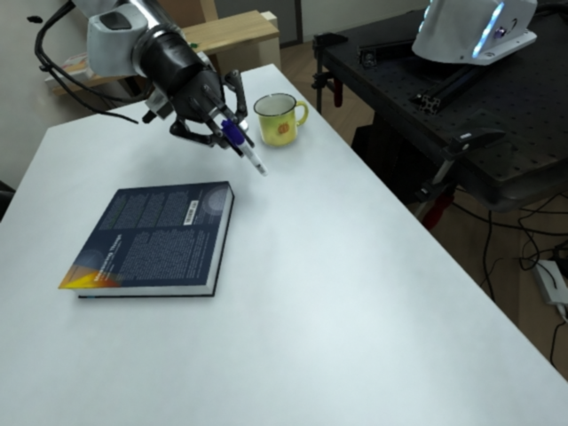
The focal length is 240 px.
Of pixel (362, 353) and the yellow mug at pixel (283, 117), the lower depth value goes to pixel (362, 353).
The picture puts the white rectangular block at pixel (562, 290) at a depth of 92 cm.
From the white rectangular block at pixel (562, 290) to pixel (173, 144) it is 149 cm.
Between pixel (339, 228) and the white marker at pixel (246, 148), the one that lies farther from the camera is pixel (339, 228).
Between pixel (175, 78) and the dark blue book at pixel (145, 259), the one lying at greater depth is the dark blue book at pixel (145, 259).
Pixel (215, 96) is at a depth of 33 cm.
